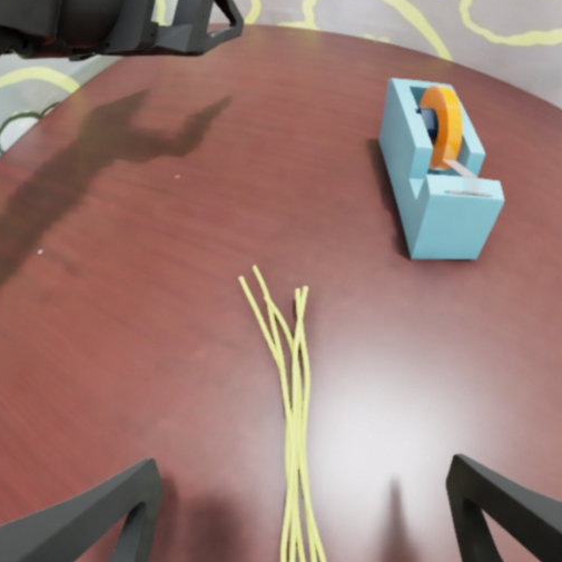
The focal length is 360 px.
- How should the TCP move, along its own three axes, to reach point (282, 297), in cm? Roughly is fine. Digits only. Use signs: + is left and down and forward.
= [+1, -3, +10]
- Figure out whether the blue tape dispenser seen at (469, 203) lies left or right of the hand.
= right
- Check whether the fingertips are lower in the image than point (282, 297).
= yes
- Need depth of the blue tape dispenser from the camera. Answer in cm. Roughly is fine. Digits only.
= 16
